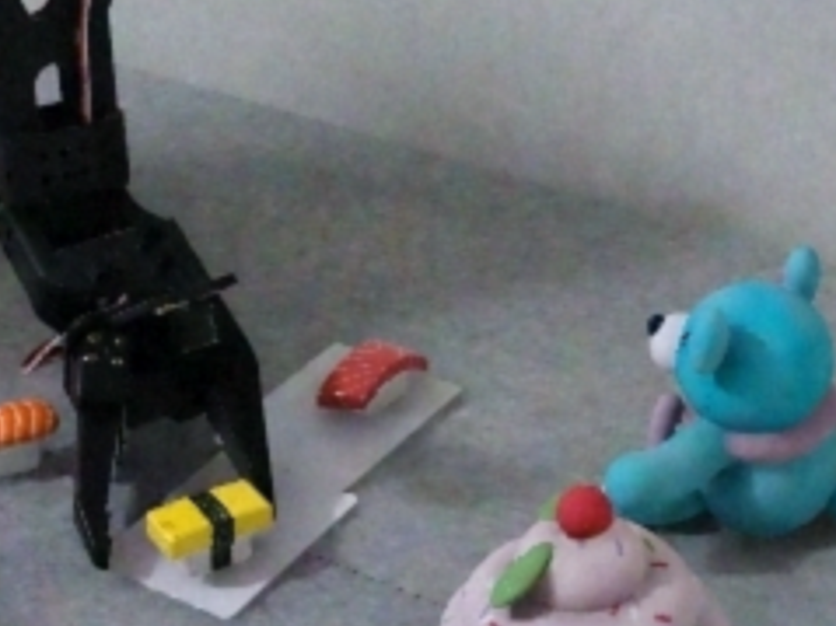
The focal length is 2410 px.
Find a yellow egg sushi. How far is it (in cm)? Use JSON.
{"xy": [208, 526], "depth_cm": 85.4}
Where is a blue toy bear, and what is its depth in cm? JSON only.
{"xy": [778, 347], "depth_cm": 84.5}
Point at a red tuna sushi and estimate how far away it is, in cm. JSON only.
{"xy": [365, 372], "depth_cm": 94.6}
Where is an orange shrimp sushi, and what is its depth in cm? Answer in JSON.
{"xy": [8, 442], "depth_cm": 91.6}
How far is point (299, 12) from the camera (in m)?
1.18
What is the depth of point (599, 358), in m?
0.99
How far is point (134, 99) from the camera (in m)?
1.21
